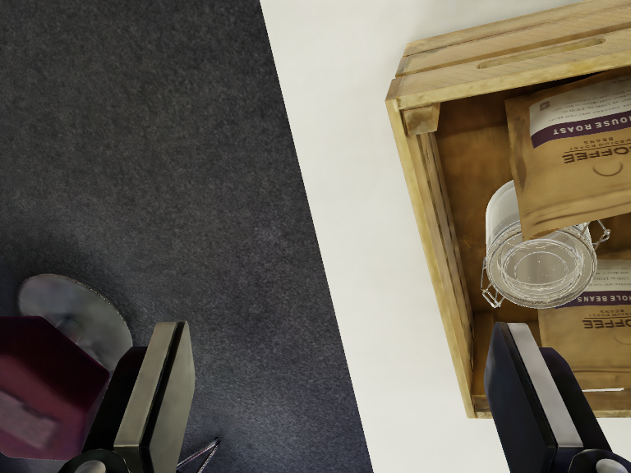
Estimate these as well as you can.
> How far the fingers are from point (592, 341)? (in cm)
43.7 centimeters
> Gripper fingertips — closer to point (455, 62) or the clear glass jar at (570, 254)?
point (455, 62)
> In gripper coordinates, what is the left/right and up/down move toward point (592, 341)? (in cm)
23.5 centimeters to the right; 24.7 centimeters down
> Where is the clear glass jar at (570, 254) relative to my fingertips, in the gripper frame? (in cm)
21.6 centimeters to the right; 18.3 centimeters down; 31.4 centimeters forward
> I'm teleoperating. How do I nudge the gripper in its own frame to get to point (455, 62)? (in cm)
10.4 centimeters to the right; 2.7 centimeters down; 34.9 centimeters forward
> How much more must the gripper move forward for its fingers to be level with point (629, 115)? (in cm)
31.8 centimeters
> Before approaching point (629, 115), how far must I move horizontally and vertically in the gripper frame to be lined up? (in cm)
23.4 centimeters to the right; 5.8 centimeters down
